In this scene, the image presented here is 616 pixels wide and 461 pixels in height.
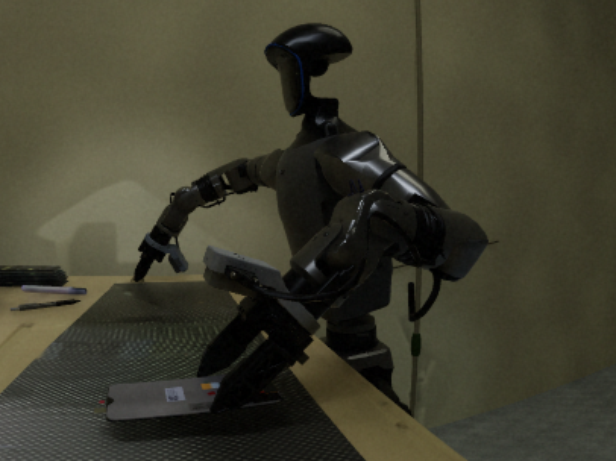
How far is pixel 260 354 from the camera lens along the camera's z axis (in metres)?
0.36

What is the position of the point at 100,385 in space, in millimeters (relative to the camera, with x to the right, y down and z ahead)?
(-222, 167, 450)

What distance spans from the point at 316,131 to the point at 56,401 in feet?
1.71

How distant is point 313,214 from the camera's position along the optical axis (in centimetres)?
67.5

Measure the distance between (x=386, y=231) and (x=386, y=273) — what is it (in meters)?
0.31

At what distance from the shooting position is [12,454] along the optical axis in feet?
0.96

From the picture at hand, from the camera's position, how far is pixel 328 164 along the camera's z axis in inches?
23.92

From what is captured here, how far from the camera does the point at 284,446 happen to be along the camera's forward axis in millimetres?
352

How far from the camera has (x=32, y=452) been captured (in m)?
0.30

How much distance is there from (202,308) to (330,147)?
0.39 metres

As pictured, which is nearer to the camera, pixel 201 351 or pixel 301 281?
pixel 301 281

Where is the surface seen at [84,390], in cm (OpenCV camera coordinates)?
(-23.5, 16.8, 43.3)

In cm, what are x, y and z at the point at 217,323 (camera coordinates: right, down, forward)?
(-14.3, 14.8, 72.3)

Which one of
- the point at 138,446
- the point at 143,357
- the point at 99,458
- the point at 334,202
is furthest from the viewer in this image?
the point at 334,202

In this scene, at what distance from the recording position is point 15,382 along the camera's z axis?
42.5 cm

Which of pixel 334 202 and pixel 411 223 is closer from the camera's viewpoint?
pixel 411 223

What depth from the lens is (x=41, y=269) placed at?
93.3cm

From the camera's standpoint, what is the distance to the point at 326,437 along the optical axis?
367 mm

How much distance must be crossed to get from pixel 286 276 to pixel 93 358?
0.30 metres

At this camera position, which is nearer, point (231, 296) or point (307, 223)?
point (307, 223)

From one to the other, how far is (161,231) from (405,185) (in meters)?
0.65

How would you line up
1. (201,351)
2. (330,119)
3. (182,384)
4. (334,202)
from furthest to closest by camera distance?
(330,119), (334,202), (201,351), (182,384)

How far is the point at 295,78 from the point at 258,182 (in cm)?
29.7
